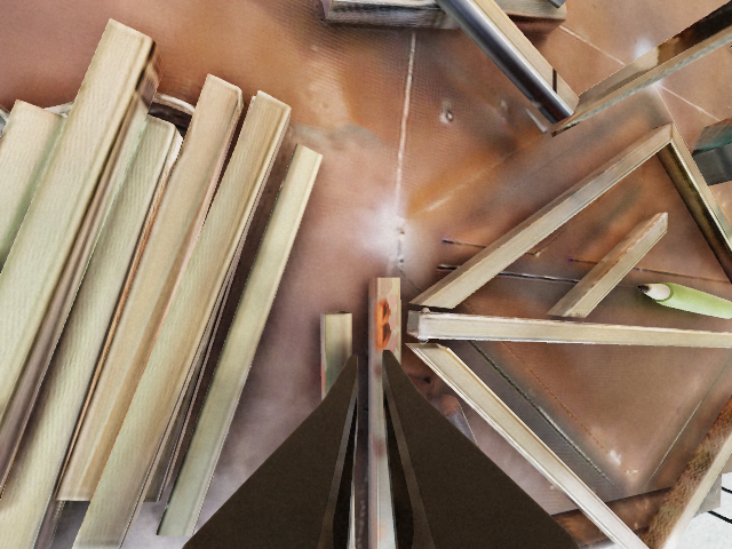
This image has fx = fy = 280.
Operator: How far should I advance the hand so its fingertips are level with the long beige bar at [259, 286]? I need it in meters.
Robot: 0.009 meters
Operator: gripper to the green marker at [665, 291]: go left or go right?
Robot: right
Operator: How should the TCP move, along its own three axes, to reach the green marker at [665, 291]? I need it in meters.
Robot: 0.209 meters right / 0.014 meters down / 0.086 meters forward
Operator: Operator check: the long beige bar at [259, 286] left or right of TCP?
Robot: left
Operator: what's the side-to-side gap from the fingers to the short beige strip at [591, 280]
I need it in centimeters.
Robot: 14.4 centimeters right
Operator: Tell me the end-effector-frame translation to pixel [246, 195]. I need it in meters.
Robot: 0.043 meters left / 0.065 meters up / 0.012 meters forward
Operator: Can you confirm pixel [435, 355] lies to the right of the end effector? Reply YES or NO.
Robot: YES
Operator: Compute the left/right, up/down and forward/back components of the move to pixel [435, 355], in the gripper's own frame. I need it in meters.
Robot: 0.031 meters right / 0.011 meters down / 0.018 meters forward
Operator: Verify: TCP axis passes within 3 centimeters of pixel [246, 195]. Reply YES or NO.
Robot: NO
